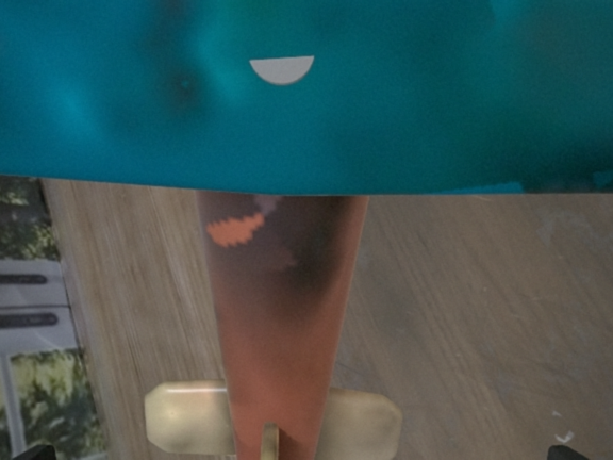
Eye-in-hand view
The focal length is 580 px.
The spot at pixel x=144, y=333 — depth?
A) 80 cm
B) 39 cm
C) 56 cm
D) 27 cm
C) 56 cm
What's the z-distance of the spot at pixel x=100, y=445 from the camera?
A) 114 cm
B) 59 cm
B) 59 cm
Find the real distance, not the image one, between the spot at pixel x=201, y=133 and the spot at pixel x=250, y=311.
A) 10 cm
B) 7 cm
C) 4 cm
B) 7 cm
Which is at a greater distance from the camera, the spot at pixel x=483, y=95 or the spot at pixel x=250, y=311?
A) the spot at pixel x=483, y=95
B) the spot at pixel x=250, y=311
B) the spot at pixel x=250, y=311
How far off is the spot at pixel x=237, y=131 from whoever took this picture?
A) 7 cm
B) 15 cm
B) 15 cm
